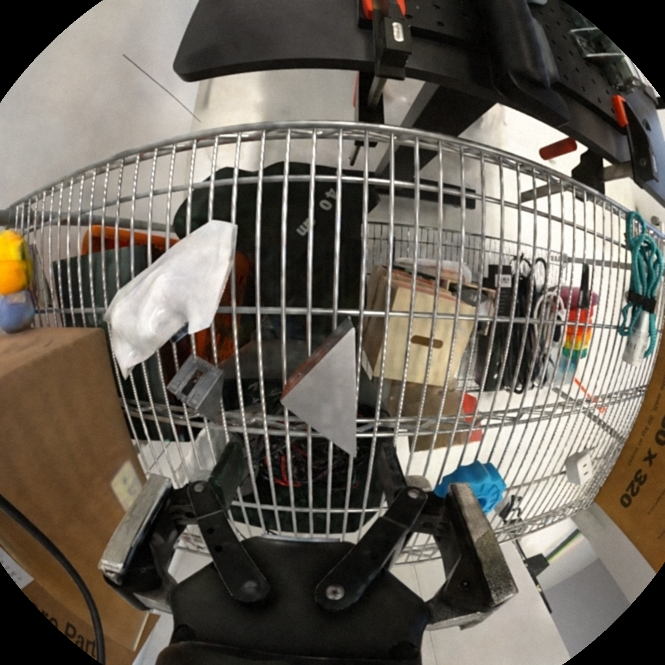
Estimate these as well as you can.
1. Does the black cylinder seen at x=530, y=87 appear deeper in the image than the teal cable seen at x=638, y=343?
no
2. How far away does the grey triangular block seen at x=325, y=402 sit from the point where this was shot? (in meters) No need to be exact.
The grey triangular block seen at x=325, y=402 sits about 0.19 m away.
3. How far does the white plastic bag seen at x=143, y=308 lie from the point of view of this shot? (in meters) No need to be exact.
Somewhere near 0.15 m.
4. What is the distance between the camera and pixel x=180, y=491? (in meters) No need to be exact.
The depth is 0.10 m.
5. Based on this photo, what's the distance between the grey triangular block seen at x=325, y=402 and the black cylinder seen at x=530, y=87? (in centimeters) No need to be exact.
roughly 26 cm
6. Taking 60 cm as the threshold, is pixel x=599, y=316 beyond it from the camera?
yes
